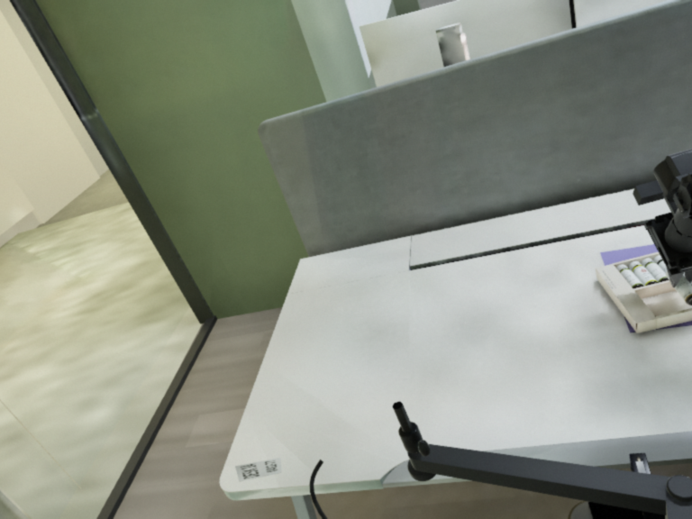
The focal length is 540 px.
nearer item, the spot at pixel (306, 231) vs the spot at pixel (315, 83) ... spot at pixel (306, 231)
the spot at pixel (346, 76)/the spot at pixel (505, 241) closer to camera ... spot at pixel (505, 241)
which nearer the spot at pixel (148, 485) or the spot at pixel (289, 361) ... spot at pixel (289, 361)
lens-to-spot at pixel (475, 108) distance (m) ... 1.32
range the spot at pixel (148, 485) to the spot at pixel (306, 231) (m) ... 1.21
the spot at pixel (475, 108)–the spot at pixel (505, 241) distance (m) ... 0.33
